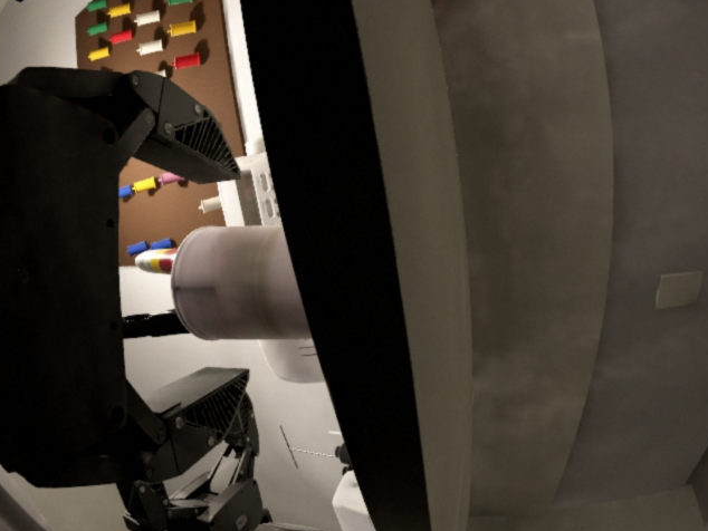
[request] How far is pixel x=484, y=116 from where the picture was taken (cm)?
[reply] 45.6 centimetres
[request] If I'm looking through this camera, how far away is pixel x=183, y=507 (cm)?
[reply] 20.1 centimetres
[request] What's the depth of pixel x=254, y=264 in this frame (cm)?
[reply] 16.7 centimetres
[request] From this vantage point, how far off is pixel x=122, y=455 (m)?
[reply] 0.089 metres
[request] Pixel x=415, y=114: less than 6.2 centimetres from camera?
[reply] No
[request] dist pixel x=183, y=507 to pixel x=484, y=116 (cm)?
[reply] 56.0 centimetres
